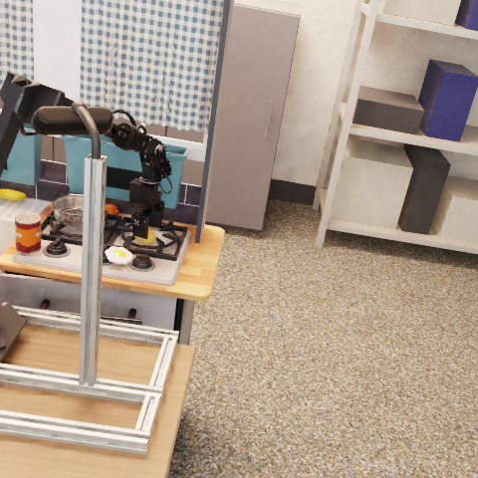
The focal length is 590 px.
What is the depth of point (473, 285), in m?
2.434
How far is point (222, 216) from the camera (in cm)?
242.4
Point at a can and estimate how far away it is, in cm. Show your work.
Location: (32, 221)
Opposite edges: (27, 212), (28, 252)
Span in the image = √((28 − 27)² + (252 − 212)²) = 40 px
Physical span ≈ 7.4 cm
Depth = focal length × physical span / span in the image = 590 × 7.4 / 40 = 109.2 cm
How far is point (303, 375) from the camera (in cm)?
173.7
